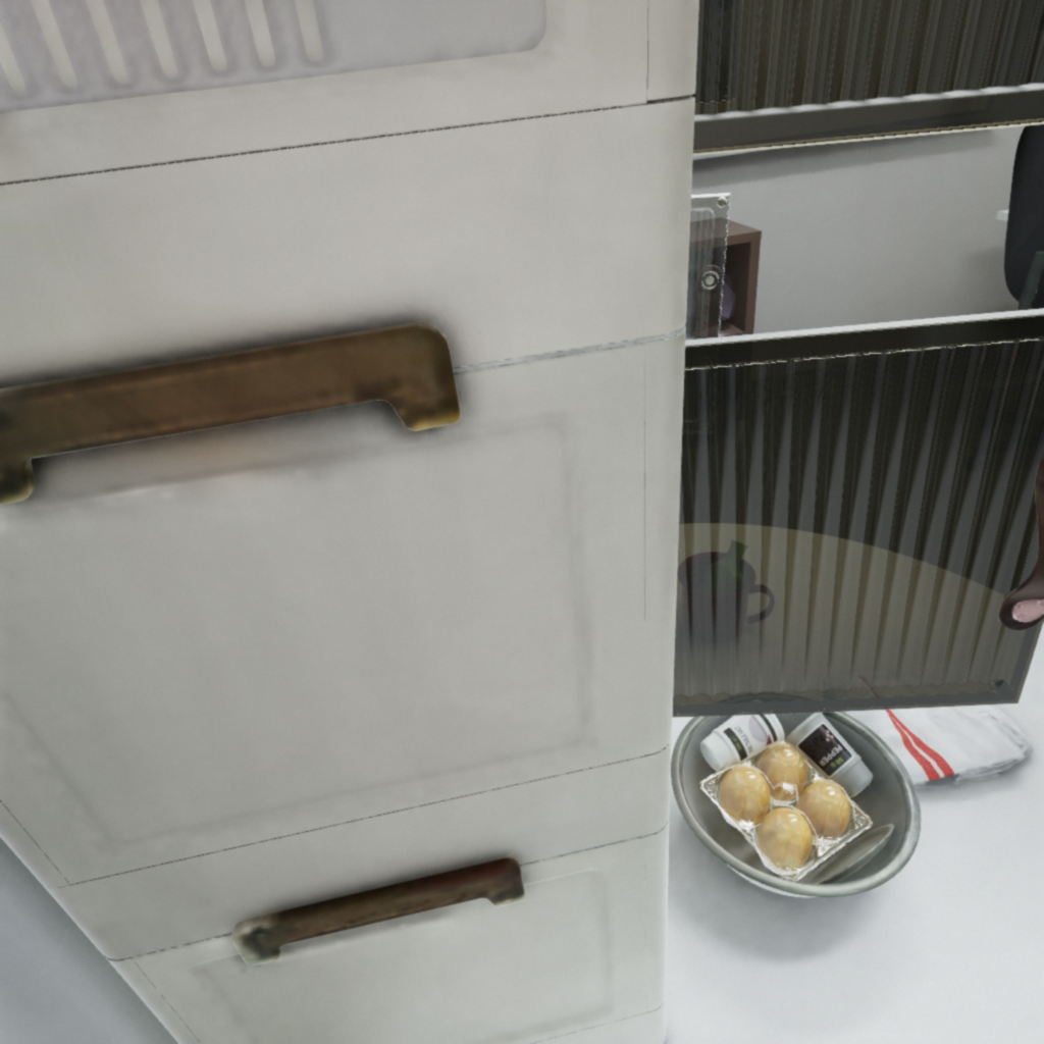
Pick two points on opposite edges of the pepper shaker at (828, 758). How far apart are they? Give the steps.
True span ≈ 3.7 cm
Edge pixels: (816, 771), (846, 742)
Apparent span = √((846 - 816)² + (771 - 742)²) = 42 px
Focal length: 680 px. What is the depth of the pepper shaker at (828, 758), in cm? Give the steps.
Distance from the camera = focal length · true span / apparent span = 680 · 3.7 / 42 = 59.9 cm
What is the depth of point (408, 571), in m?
0.247
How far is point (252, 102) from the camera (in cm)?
16.4
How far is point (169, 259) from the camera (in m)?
0.178
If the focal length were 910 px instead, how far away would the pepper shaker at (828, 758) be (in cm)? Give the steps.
Distance from the camera = focal length · true span / apparent span = 910 · 3.7 / 42 = 80.2 cm
